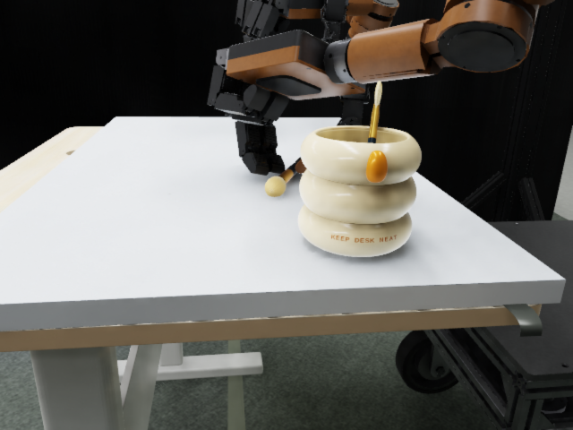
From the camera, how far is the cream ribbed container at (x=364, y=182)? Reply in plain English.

393 millimeters from the camera.

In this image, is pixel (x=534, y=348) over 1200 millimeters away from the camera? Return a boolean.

false

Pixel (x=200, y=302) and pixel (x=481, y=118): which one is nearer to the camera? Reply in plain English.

Pixel (x=200, y=302) sits closer.

